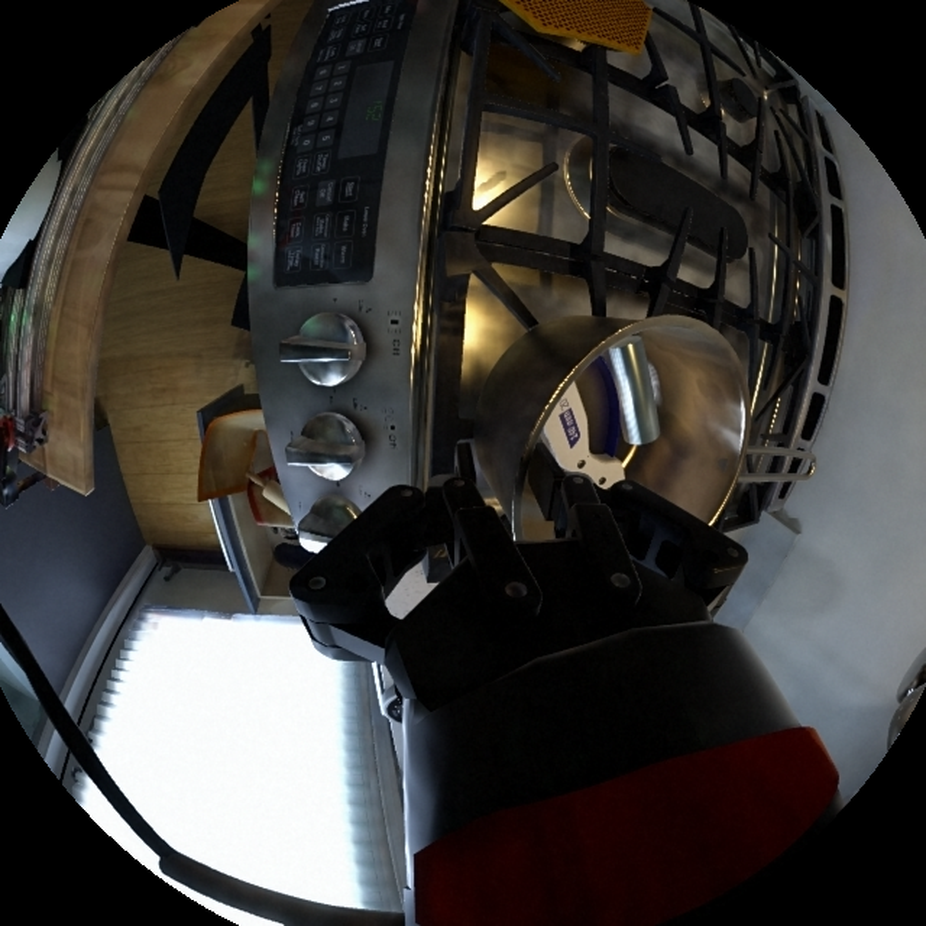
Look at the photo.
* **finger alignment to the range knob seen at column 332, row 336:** Left 3.9 in, up 2.2 in.
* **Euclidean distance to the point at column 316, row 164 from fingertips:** 9.9 in.
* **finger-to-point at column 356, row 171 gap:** 8.7 in.
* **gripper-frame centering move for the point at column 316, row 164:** Left 4.7 in, up 7.5 in.
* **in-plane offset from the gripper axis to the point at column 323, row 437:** Left 4.4 in, down 0.5 in.
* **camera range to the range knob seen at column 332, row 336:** 8.2 in.
